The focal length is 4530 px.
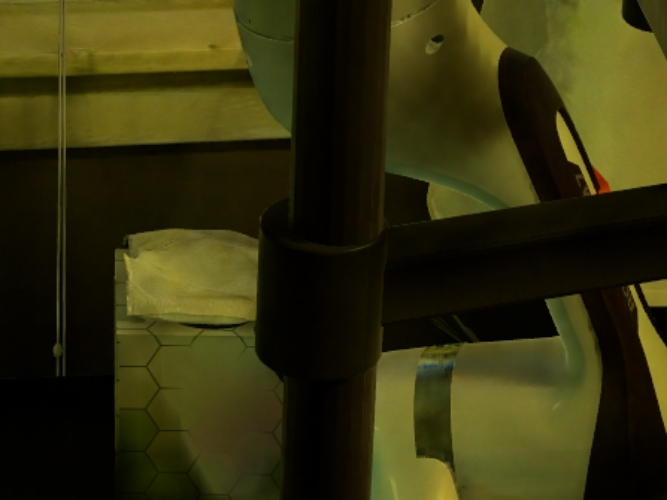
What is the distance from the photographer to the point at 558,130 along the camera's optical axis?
2.20 metres

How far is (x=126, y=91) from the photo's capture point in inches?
112.08

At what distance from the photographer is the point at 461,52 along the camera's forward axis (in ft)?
7.12

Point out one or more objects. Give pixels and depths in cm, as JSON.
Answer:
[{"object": "crumpled tissue", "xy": [185, 258], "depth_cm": 265.3}]

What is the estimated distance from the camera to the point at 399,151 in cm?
217.6

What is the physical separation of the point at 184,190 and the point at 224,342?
0.31 meters

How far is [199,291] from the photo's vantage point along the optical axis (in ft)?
8.62

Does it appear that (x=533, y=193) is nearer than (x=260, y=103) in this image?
Yes

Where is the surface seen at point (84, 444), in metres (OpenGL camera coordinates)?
(-0.151, -0.118, -2.747)

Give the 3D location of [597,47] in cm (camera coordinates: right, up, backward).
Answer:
(14.0, 10.8, -240.4)

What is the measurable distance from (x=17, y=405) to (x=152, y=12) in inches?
10.56

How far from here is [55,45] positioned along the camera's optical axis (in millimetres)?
2811

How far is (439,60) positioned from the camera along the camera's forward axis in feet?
7.09

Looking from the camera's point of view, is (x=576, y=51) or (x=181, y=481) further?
(x=181, y=481)

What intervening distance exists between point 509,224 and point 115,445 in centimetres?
82.9

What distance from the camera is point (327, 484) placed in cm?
184.1

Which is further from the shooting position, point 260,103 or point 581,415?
point 260,103

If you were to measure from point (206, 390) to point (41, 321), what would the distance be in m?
0.33
